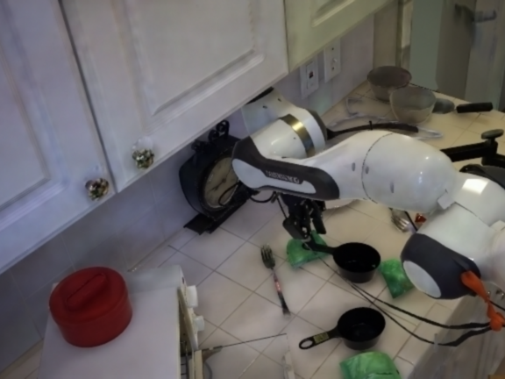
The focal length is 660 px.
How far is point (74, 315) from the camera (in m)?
1.01
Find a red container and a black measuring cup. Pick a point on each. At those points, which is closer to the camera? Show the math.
Red container: at (99, 296), depth ≈ 103.8 cm
Black measuring cup: at (357, 257), depth ≈ 142.4 cm
Depths: 103.8 < 142.4
Closer: red container
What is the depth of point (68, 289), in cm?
105.2
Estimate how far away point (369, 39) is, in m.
1.94
